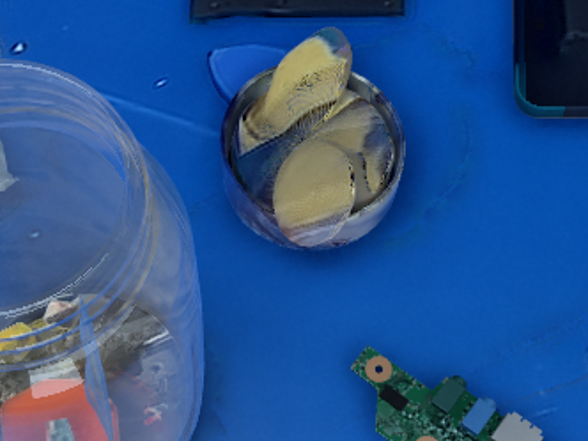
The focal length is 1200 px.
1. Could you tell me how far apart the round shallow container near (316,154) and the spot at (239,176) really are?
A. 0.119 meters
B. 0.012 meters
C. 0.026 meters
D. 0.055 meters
C. 0.026 meters
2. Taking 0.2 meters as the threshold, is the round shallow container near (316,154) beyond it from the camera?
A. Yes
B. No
A. Yes
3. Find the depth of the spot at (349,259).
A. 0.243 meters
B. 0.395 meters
B. 0.395 meters
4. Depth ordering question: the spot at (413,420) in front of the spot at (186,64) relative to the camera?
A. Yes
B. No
A. Yes
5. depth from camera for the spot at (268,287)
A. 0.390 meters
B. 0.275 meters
A. 0.390 meters
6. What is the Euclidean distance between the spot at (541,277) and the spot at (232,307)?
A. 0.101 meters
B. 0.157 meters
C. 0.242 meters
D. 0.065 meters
A. 0.101 meters
